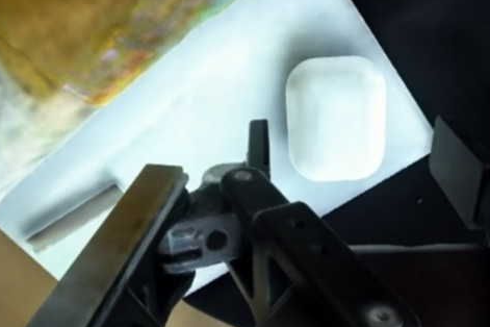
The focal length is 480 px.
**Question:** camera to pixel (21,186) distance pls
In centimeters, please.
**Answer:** 22.9

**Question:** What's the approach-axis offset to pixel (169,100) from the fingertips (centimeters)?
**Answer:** 4.3

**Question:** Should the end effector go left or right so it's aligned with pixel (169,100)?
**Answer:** left

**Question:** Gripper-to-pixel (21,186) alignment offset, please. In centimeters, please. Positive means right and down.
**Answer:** [-14.5, +4.5]

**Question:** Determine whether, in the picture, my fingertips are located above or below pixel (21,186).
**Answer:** above

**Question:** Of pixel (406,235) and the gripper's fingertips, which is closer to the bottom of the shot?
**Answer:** pixel (406,235)

